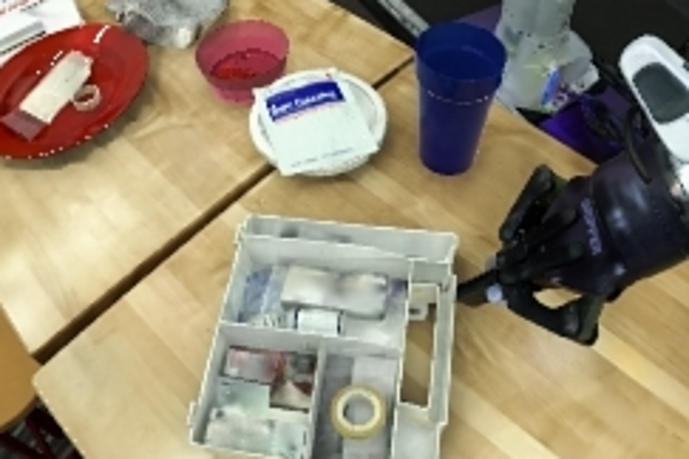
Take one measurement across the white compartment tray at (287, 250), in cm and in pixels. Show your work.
Real span ≈ 20.6 cm
Endpoints: (215, 336), (450, 359)
Span in pixels = √((450 - 215)² + (359 - 336)²) = 236 px
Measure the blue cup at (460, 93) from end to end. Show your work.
Real span ≈ 15.7 cm
Endpoints: (460, 23), (460, 172)
Span in pixels = 172 - 23 = 149 px
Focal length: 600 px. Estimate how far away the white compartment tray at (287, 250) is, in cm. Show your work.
Depth = focal length · real span / span in pixels = 600 · 20.6 / 236 = 52.4 cm
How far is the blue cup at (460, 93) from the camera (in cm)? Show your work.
Depth = focal length · real span / span in pixels = 600 · 15.7 / 149 = 63.2 cm
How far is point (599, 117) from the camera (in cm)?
93.3
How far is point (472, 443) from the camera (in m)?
0.481
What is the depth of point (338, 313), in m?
0.521
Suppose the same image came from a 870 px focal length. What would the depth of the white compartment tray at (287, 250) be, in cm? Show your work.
Depth = focal length · real span / span in pixels = 870 · 20.6 / 236 = 75.9 cm
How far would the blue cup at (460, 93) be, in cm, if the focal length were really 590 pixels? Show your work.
Depth = focal length · real span / span in pixels = 590 · 15.7 / 149 = 62.2 cm
